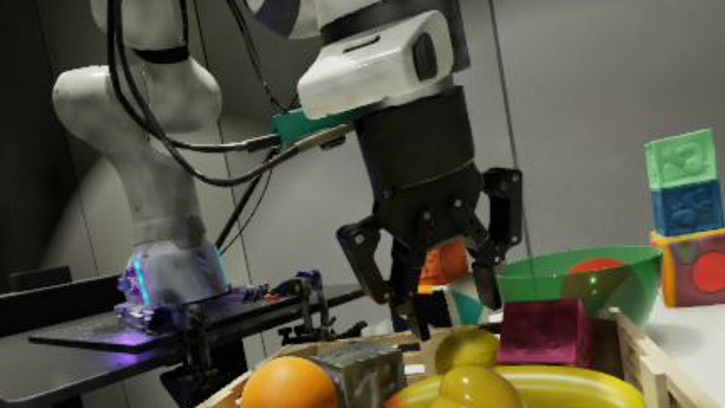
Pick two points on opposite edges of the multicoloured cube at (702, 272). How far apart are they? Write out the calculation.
Real size: about 8.0 cm
Opposite edges: (698, 231), (706, 305)
Size in pixels = sqrt((706 - 698)^2 + (305 - 231)^2) = 74 px
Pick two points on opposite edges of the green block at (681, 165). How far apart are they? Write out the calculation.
Real size: about 5.3 cm
Opposite edges: (677, 136), (685, 184)
Size in pixels = sqrt((685 - 677)^2 + (184 - 136)^2) = 49 px
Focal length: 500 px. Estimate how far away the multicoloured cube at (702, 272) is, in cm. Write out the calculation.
Distance = focal length * real size / size in pixels = 500 * 8.0 / 74 = 54.1 cm
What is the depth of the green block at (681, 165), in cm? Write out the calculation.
Distance = focal length * real size / size in pixels = 500 * 5.3 / 49 = 54.1 cm
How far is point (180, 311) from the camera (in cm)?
60.2
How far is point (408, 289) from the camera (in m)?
0.353
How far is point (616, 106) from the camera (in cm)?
135.4
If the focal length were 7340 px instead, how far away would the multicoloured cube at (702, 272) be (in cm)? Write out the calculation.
Distance = focal length * real size / size in pixels = 7340 * 8.0 / 74 = 793.5 cm
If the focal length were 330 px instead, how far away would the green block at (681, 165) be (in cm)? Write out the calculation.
Distance = focal length * real size / size in pixels = 330 * 5.3 / 49 = 35.7 cm
